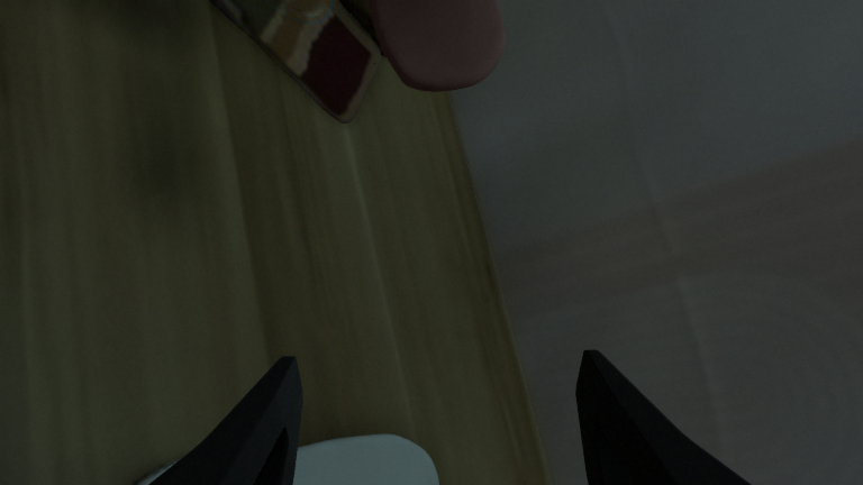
the striped crew sock at column 297, row 39 forward distance from tips along the tool axis (cm): 28.3
Euclidean distance to the point at column 480, row 20 from fingertips (cm): 12.9
the point at column 75, row 170 camera distance (cm): 24.7
left/right shift for the striped crew sock at column 297, row 39 (cm): left by 8.5
